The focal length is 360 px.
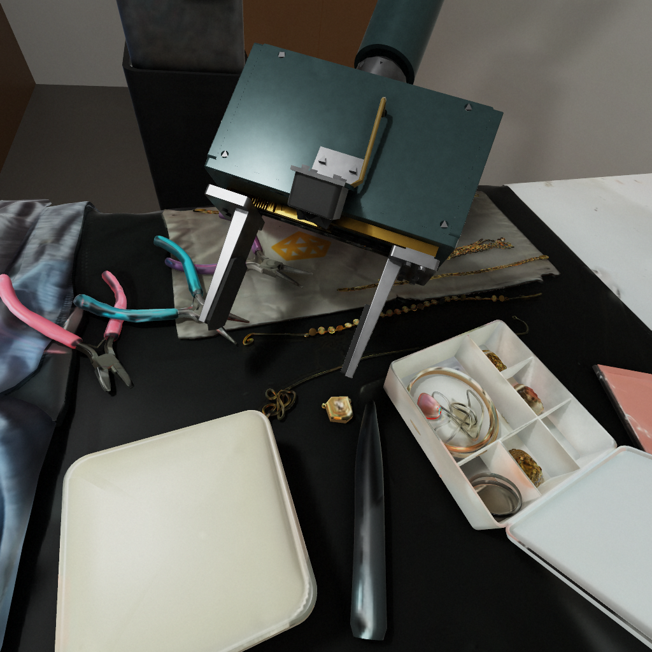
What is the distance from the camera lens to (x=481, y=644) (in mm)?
187

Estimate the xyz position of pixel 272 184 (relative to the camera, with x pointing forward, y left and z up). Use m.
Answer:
(0.204, 0.030, 0.080)

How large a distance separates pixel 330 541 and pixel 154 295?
223mm

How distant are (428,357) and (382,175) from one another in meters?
0.14

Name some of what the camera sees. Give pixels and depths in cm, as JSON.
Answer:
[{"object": "teal handled pliers", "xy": [85, 301], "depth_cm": 25.8}, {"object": "cream jewellery case", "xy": [233, 548], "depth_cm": 15.7}, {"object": "pink pendant", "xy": [433, 407], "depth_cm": 25.8}, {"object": "pink handled cutters", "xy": [7, 289], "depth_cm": 23.3}, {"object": "tangled necklace", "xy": [279, 399], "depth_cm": 24.8}, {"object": "silver rings", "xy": [506, 504], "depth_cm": 21.6}]

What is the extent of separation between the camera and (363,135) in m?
0.20

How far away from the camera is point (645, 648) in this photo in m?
0.20

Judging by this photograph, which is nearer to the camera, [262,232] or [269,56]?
[269,56]

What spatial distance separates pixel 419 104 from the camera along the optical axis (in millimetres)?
202

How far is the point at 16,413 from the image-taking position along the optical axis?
0.21 m

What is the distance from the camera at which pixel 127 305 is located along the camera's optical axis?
280mm

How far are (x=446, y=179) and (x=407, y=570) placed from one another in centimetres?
21.8

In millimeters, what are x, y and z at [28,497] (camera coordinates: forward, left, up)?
(187, 154, -89)

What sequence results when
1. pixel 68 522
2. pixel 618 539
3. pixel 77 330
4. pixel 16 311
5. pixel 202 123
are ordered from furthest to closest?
pixel 202 123, pixel 77 330, pixel 16 311, pixel 618 539, pixel 68 522

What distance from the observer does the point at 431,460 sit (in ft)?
0.78

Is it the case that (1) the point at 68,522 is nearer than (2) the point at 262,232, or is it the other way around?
(1) the point at 68,522

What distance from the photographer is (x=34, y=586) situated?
0.584 feet

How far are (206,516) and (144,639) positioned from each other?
45mm
